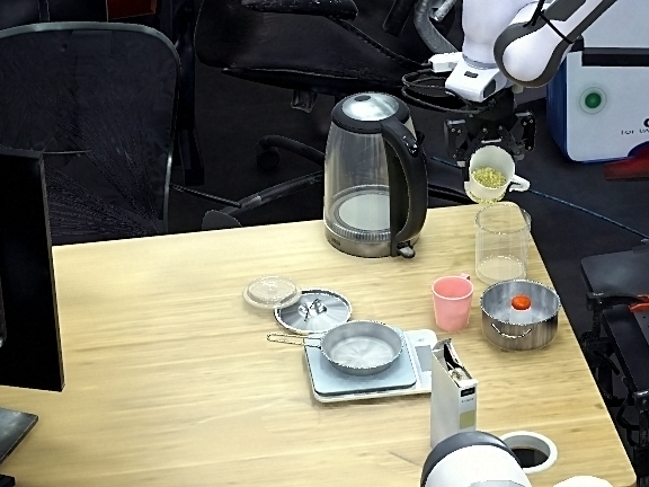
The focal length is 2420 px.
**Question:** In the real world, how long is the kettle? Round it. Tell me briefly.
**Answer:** About 0.3 m.

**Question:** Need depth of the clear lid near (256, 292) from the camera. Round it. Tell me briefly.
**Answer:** 3.7 m, roughly.

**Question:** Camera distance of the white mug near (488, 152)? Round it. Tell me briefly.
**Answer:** Somewhere near 3.8 m.

